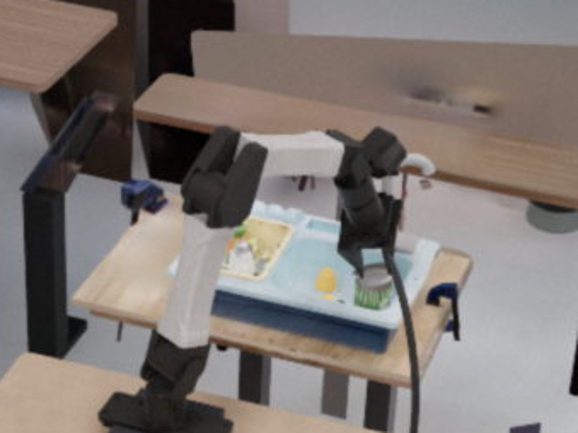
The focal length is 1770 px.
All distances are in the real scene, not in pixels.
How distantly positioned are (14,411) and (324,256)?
605 millimetres

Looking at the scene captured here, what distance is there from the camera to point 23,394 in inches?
109.23

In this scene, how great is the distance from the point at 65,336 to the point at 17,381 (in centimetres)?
117.1

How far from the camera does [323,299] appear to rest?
2.844m

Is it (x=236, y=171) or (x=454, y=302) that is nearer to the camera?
(x=236, y=171)

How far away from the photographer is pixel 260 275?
288.1 cm

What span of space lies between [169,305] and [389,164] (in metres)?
0.425

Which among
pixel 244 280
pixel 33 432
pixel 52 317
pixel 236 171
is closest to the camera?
pixel 236 171

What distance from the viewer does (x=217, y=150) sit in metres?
2.546

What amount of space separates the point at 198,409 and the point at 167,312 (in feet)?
0.646

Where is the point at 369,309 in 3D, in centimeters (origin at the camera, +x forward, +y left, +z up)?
(282.5, -12.8, -14.8)

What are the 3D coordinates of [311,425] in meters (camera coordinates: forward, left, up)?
(2.742, -0.034, -0.323)

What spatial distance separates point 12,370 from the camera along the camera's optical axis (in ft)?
9.276

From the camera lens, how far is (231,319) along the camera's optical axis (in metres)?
2.924

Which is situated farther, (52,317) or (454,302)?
(52,317)

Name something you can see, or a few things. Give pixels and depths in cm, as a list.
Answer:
- dark blue clamp [144, 200]: 315.7 cm

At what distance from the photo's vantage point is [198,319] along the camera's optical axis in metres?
2.603

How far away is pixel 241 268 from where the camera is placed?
9.603 ft
